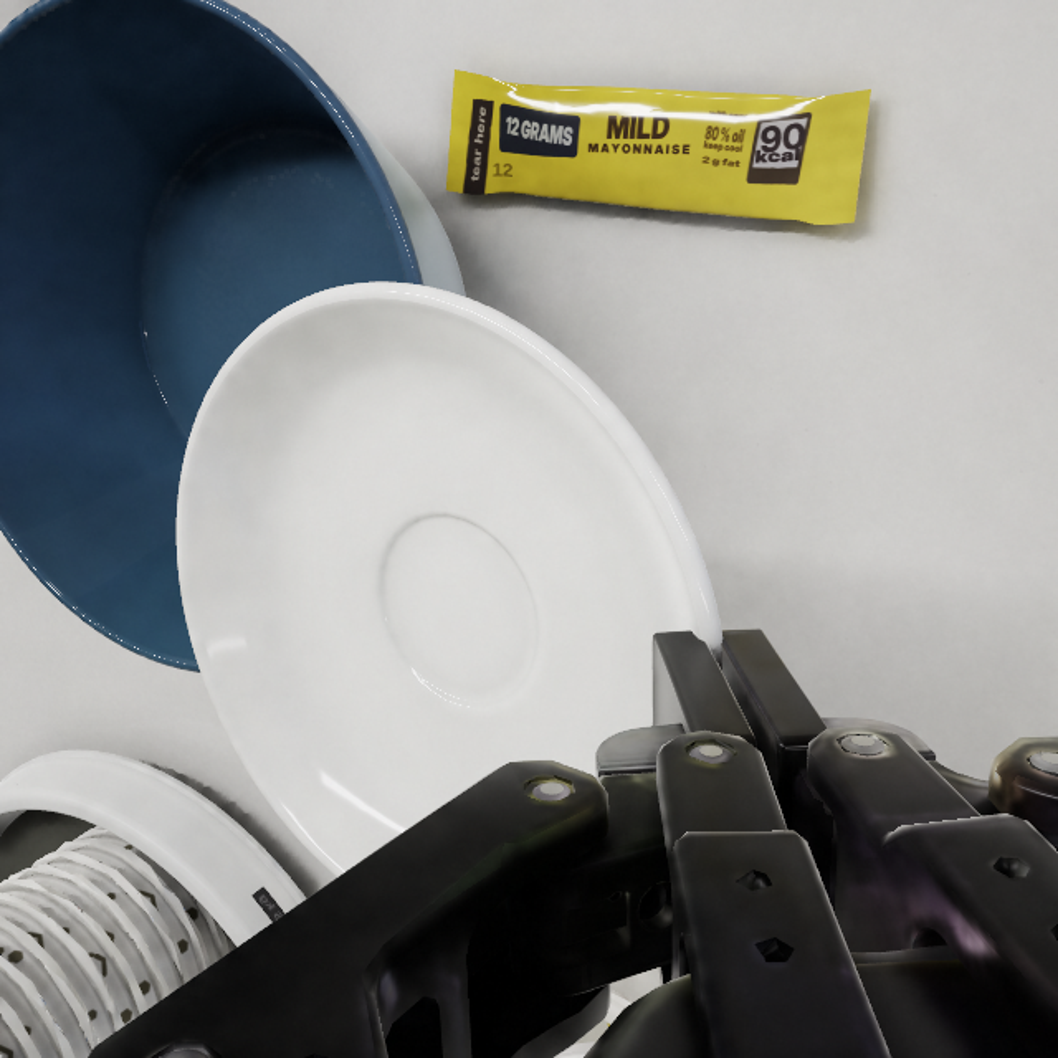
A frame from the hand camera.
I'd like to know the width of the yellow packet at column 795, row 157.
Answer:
roughly 2.8 cm
